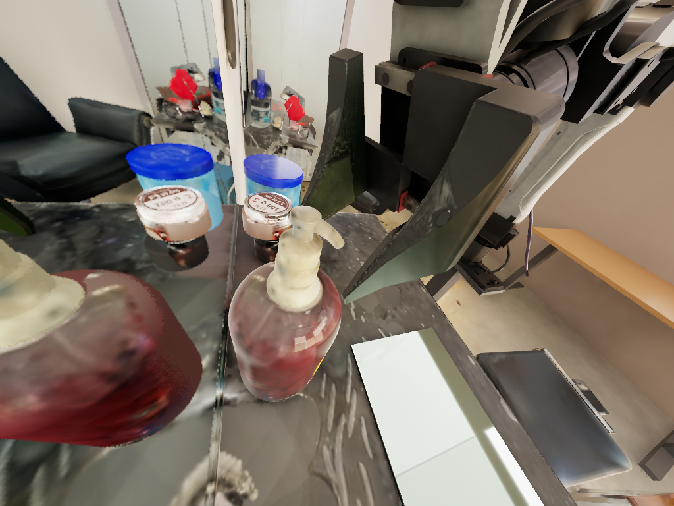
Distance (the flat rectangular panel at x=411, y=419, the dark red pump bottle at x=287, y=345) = 22 cm
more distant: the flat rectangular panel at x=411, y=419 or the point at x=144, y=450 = The flat rectangular panel at x=411, y=419
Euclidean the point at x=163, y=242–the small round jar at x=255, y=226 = 21 cm
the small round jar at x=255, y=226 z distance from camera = 31 cm
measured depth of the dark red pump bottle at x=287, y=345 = 14 cm
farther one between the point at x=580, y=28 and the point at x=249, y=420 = The point at x=249, y=420
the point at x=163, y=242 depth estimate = 11 cm
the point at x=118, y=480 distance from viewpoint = 7 cm
